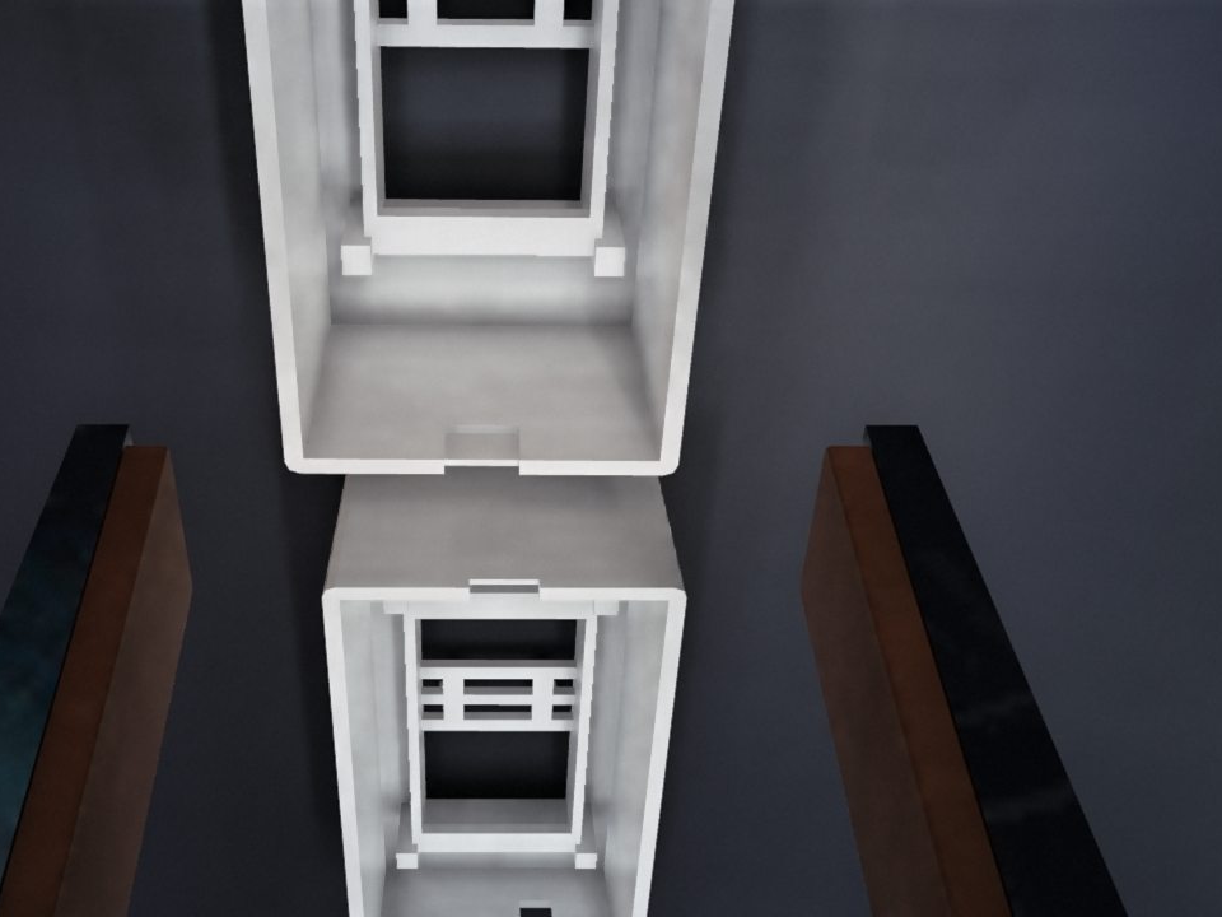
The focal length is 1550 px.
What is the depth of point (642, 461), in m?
0.143
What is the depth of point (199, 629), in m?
0.190
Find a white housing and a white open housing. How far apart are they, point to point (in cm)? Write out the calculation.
White housing: at (553, 531), depth: about 16.0 cm
White open housing: at (455, 354), depth: about 15.4 cm
Gap across the image: about 2.0 cm
Depth gap = 16.0 - 15.4 = 0.6 cm
Distance = sqrt(gap across the image^2 + depth gap^2) = sqrt(2.0^2 + 0.6^2) = 2.1 cm
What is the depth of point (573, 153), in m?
0.148
